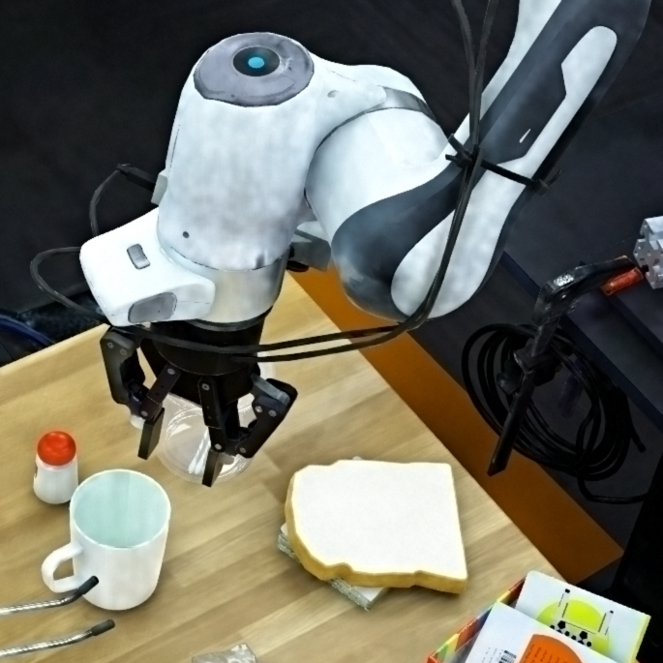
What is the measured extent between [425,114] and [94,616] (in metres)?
0.48

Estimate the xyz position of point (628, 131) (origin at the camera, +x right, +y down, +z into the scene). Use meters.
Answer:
(0.275, -0.186, 1.908)

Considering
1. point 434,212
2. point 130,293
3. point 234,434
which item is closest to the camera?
point 434,212

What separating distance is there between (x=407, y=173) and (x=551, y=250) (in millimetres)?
589

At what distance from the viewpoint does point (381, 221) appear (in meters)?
1.21

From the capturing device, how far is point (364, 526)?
1.56 metres

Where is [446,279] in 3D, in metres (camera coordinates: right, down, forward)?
(0.068, -0.031, 1.222)

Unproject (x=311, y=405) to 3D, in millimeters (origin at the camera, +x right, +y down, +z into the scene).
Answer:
(-17, 60, 1682)

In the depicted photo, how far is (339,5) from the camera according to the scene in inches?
126.93

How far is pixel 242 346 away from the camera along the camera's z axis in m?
1.34

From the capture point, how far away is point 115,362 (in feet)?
4.63

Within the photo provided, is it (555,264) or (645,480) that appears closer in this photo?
(555,264)

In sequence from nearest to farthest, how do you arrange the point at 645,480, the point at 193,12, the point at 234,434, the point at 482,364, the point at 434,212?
the point at 434,212, the point at 234,434, the point at 482,364, the point at 645,480, the point at 193,12

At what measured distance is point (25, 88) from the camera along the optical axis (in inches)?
118.54

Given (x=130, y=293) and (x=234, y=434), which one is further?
(x=234, y=434)

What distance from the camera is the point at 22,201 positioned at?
2.85m

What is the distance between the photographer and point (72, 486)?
5.180 feet

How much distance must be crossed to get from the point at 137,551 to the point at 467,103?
1.74 m

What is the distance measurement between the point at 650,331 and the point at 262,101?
2.012ft

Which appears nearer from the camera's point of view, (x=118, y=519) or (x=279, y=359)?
(x=279, y=359)

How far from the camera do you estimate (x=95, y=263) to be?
1302mm

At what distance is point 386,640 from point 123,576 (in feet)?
0.67

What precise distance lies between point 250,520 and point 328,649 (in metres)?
0.13
